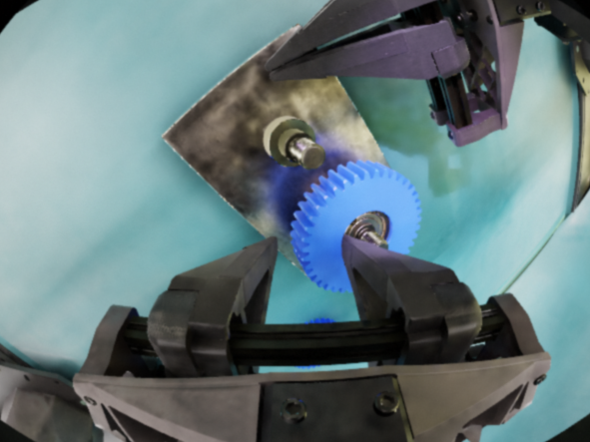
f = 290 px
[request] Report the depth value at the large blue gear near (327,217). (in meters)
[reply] 0.151 meters
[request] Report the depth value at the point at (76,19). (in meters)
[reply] 0.109 meters
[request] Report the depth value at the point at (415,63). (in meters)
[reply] 0.106 meters
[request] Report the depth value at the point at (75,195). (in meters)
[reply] 0.158 meters
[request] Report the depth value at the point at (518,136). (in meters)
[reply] 0.274 meters
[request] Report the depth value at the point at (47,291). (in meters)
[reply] 0.178 meters
